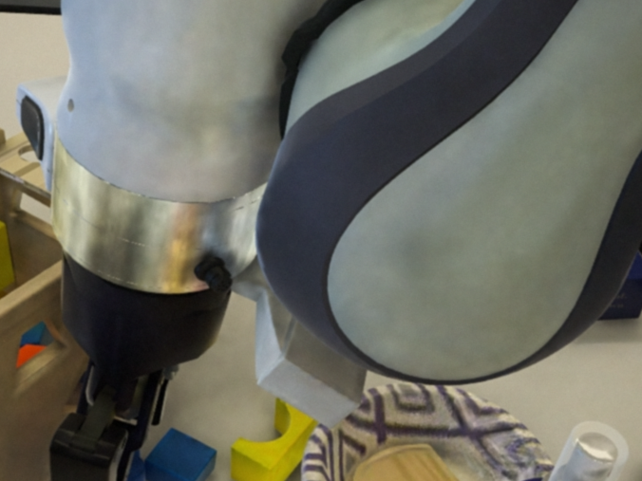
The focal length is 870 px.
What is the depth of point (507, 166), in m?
0.20
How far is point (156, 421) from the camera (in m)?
0.50
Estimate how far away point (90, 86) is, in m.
0.29
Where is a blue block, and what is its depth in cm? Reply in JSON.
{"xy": [164, 464], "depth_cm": 50.6}
